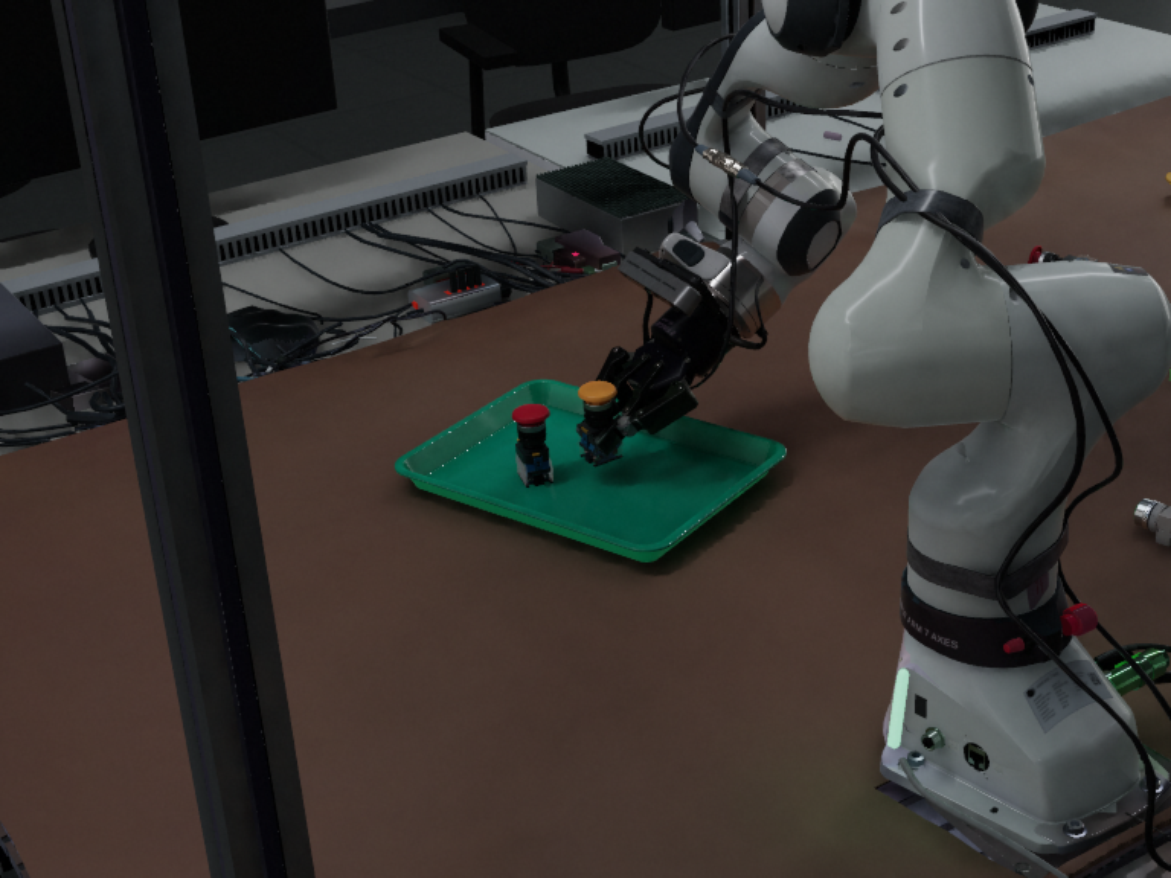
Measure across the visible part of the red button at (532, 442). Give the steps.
True size ≈ 8.6 cm
Opposite edges: (530, 404), (535, 486)
Size in the image = √((535 − 530)² + (486 − 404)²) = 82 px
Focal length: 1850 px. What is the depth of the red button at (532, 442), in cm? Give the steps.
Depth = focal length × true size ÷ size in the image = 1850 × 8.6 ÷ 82 = 194.0 cm
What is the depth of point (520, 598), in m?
1.701
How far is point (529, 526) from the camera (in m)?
1.818
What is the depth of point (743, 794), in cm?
142.9
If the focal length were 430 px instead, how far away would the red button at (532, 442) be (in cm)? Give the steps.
Depth = focal length × true size ÷ size in the image = 430 × 8.6 ÷ 82 = 45.1 cm
